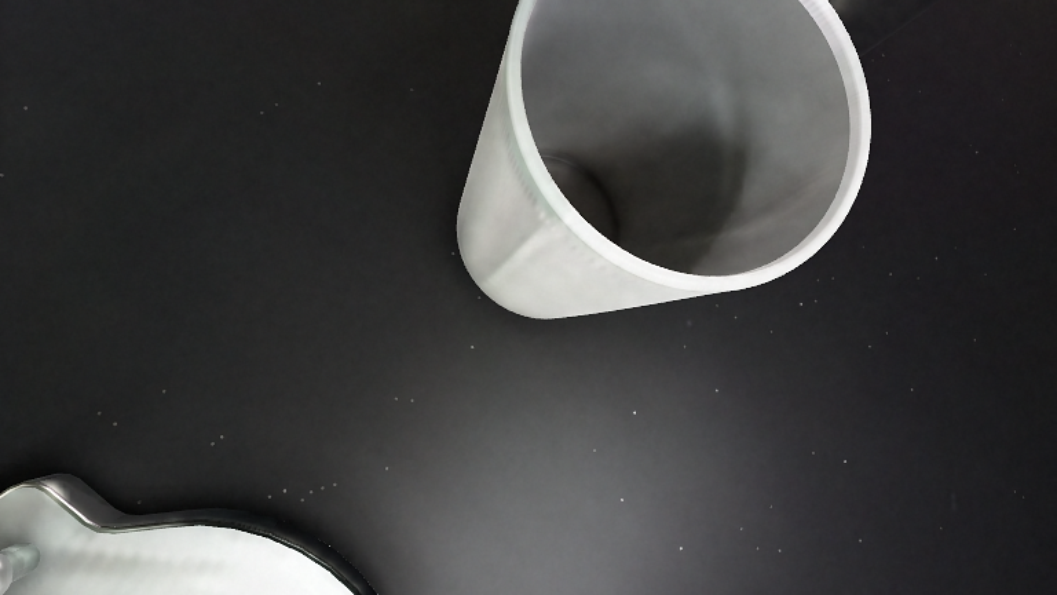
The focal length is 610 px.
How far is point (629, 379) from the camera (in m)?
0.25
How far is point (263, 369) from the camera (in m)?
0.21
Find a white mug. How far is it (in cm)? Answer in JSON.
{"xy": [607, 98], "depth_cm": 20.3}
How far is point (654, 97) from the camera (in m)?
0.19
